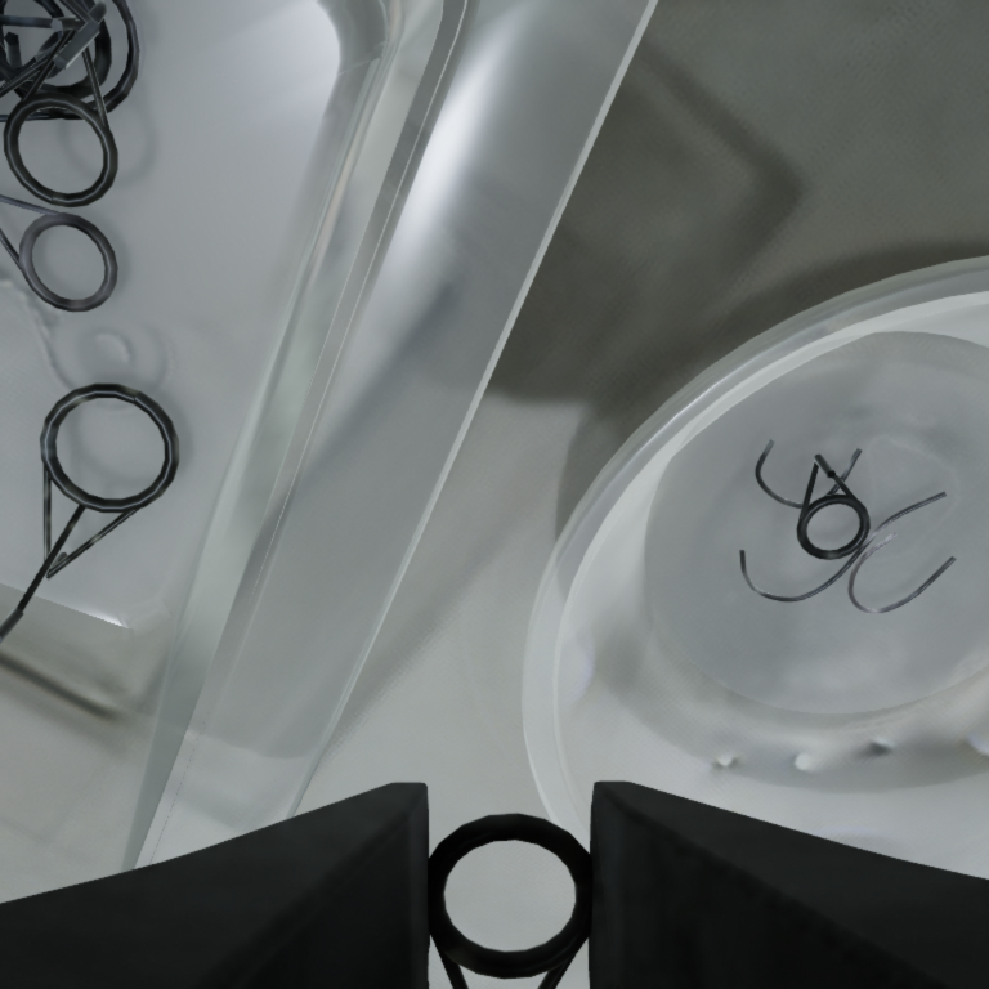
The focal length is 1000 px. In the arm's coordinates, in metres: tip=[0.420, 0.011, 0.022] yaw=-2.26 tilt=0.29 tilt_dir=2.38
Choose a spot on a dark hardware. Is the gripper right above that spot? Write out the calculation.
Dark hardware: pixel (101, 124)
Going straight down, the gripper lands at: (510, 363)
Error right in the picture ≈ -0.056 m
Error up in the picture ≈ 0.038 m
Picture right, in the arm's axes = (cos(yaw), sin(yaw)) = (cos(-2.26), sin(-2.26)) = (-0.636, -0.772)
Picture up, in the arm's axes = (-sin(yaw), cos(yaw)) = (0.772, -0.636)
Move = error right × picture right + error up × picture up = -0.056 × (-0.636, -0.772) + 0.038 × (0.772, -0.636) = (0.065, 0.019) m
New position = tip + move = (0.420, 0.011) + (0.065, 0.019) = (0.485, 0.030) m
Distance to move = √(0.065² + 0.019²) = 0.068 m
Lined up (within 0.02 m)? 0.068 ≥ 0.02, so no
